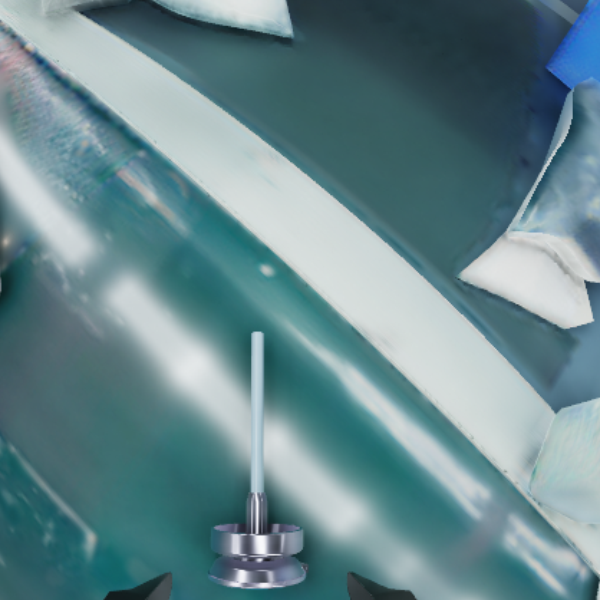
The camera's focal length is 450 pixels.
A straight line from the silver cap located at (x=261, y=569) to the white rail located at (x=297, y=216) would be 17.1 cm long.
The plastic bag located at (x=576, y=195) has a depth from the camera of 20.3 cm.
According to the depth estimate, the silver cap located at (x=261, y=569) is 15.4 cm from the camera.
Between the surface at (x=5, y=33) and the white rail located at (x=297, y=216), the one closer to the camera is the white rail located at (x=297, y=216).
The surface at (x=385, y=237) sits 24.7 cm from the camera.
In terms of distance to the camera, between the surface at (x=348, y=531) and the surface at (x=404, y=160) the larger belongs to the surface at (x=404, y=160).
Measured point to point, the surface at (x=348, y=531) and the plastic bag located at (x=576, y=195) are 20.6 cm apart.
